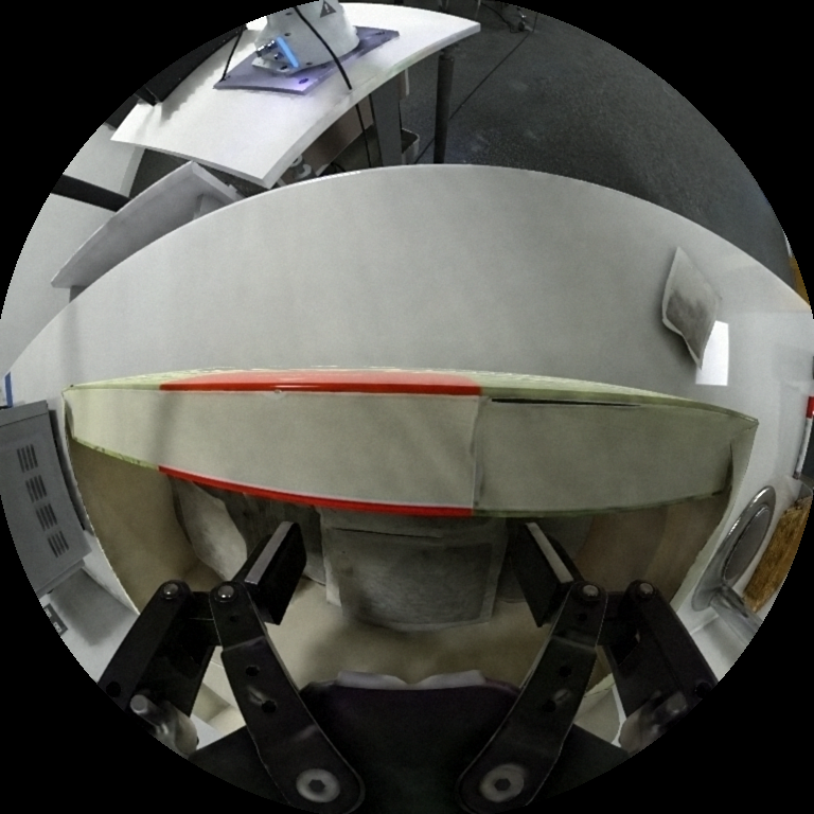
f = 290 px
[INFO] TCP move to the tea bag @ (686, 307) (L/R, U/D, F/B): Right: 20.6 centimeters, then up: 11.9 centimeters, then forward: 4.1 centimeters
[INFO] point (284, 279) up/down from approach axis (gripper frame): Up: 12.1 centimeters
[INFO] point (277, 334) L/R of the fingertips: Left
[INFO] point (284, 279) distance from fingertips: 16.1 centimeters
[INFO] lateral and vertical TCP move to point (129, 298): Left: 26.7 centimeters, then up: 14.2 centimeters
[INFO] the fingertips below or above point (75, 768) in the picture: Above
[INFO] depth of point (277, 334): 16.6 centimeters
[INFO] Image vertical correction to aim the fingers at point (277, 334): Up
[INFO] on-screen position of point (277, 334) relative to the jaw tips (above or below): Above
